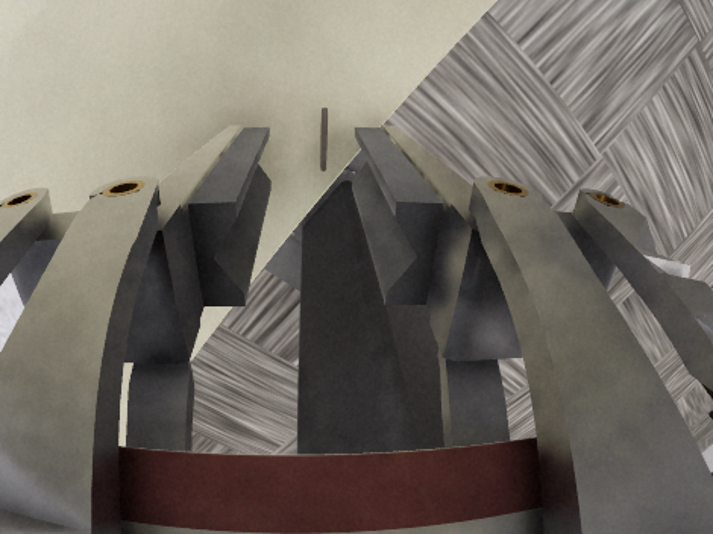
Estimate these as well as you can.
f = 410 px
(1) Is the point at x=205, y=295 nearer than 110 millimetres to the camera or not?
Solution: Yep
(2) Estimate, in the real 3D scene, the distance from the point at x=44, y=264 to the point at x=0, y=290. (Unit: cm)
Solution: 14.8
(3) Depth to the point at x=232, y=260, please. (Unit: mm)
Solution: 70
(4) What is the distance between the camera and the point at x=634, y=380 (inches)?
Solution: 0.9
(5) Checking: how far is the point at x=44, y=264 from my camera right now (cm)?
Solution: 4.6
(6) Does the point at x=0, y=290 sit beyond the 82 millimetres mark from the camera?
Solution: Yep
